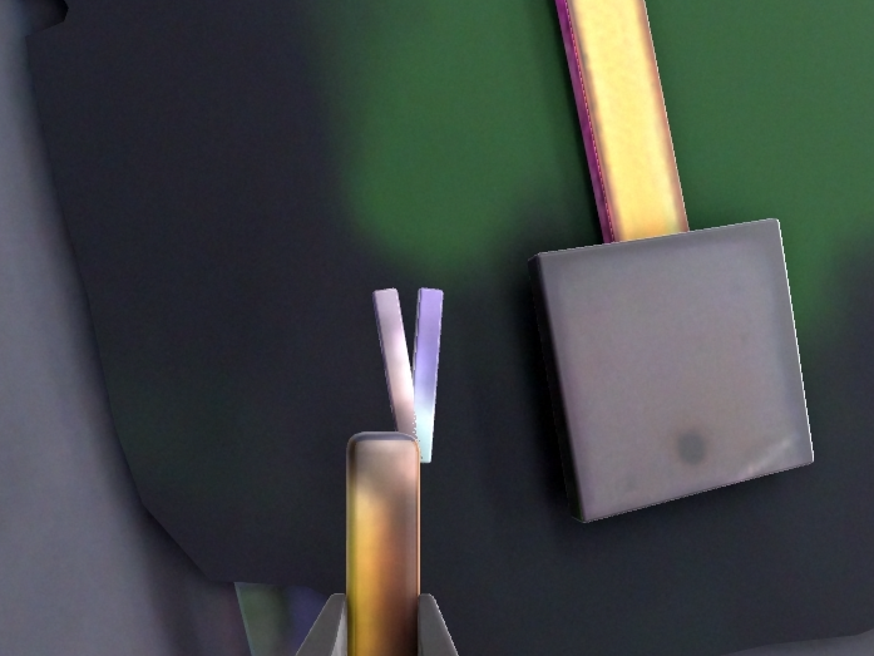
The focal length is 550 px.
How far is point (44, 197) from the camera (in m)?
0.183
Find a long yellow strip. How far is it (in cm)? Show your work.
Position in the image: (648, 164)
Edge pixels: (571, 83), (657, 66)
Size in the image = √((657 − 571)² + (83 − 66)²) = 88 px
Real size ≈ 3.3 cm
Distance from the camera = focal length × real size / size in the image = 550 × 3.3 / 88 = 20.6 cm
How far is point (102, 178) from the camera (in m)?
0.180
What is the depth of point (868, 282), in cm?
23.7
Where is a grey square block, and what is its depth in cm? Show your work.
Position in the image: (633, 335)
Edge pixels: (652, 237), (694, 493)
Size in the image = √((694 − 652)² + (493 − 237)²) = 259 px
Real size ≈ 9.4 cm
Distance from the camera = focal length × real size / size in the image = 550 × 9.4 / 259 = 20.0 cm
